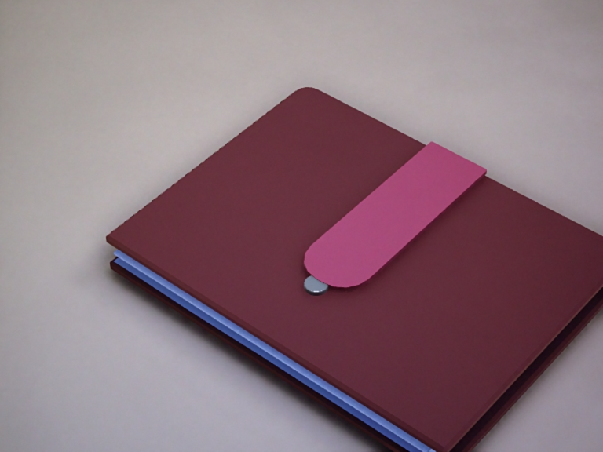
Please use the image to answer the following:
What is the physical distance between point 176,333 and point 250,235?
0.031m

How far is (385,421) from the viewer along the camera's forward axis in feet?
1.050

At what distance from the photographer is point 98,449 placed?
328mm

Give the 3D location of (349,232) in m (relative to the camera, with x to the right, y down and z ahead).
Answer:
(0.012, 0.002, 0.357)

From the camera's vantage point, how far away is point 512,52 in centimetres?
43.1

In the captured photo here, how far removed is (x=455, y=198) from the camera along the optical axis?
1.197 ft

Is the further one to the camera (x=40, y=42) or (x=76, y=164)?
(x=40, y=42)

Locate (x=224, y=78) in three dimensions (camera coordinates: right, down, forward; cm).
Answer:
(-2.3, -4.4, 42.4)

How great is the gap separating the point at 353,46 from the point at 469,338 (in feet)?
0.429

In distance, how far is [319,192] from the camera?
0.369 metres

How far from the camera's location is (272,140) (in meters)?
0.384

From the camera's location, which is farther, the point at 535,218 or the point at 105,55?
the point at 105,55

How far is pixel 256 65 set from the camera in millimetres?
428

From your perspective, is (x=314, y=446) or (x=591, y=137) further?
(x=591, y=137)

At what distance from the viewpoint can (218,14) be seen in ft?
1.465

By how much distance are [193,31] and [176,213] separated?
95mm

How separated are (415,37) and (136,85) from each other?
0.283 ft
